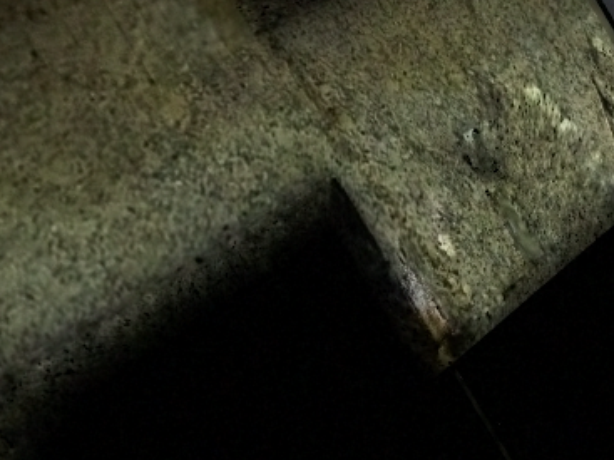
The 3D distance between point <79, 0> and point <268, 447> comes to 0.7 metres.
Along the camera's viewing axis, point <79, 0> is 1.7 metres out.
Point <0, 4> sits 1.7 metres from the camera.
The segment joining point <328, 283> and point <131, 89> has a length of 0.4 metres.
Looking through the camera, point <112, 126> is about 1.7 metres away.
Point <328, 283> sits 1.8 metres from the camera.
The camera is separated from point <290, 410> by 1.7 metres.
